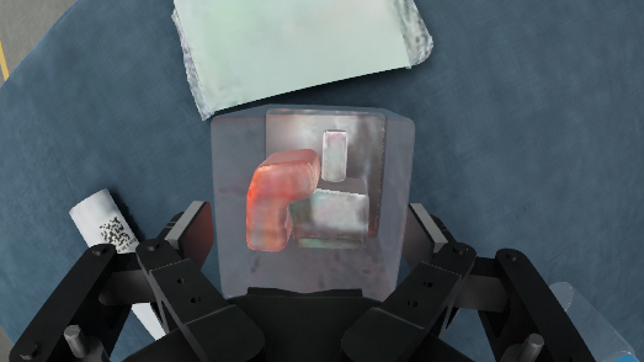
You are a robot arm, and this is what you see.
wrist-cam end effector alignment to the dustpan near (297, 21) - left: 0.7 cm; up: 9.3 cm
forward distance from fingertips along the gripper's pointing direction to the dustpan near (297, 21) - 6.5 cm
the surface at (191, 95) side relative to gripper (left/right) - left
